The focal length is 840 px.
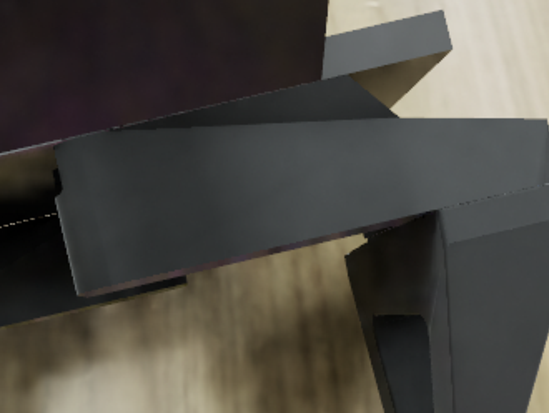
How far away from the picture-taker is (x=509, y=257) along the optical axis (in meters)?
0.12

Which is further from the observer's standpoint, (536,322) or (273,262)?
(273,262)

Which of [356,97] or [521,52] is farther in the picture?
[521,52]

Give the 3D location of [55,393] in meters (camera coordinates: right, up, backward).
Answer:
(-0.050, -0.043, -0.184)

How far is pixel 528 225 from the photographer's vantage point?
12.0 cm

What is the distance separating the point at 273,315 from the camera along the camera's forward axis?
0.20m

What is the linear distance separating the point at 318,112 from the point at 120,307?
0.303ft

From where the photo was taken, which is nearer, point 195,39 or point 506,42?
point 195,39

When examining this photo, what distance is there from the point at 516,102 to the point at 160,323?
0.355 ft

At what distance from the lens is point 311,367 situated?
0.19m

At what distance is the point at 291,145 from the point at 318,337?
82 mm

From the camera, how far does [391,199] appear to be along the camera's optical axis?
119mm

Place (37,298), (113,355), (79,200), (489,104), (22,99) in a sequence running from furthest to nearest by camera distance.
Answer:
1. (489,104)
2. (113,355)
3. (37,298)
4. (79,200)
5. (22,99)

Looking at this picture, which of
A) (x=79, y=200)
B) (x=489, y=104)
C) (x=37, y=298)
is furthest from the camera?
(x=489, y=104)

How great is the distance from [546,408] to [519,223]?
8.3 centimetres

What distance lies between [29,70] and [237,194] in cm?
6.3

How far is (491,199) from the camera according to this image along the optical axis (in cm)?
12.0

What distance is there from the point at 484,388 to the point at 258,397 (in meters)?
0.07

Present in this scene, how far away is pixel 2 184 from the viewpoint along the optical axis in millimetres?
132

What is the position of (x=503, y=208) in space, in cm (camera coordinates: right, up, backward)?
(3.1, -0.1, -12.0)

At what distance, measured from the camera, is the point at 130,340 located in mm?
191

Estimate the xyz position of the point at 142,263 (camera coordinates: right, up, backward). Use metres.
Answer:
(-0.018, -0.008, -0.114)

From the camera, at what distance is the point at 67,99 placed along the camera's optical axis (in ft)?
0.20
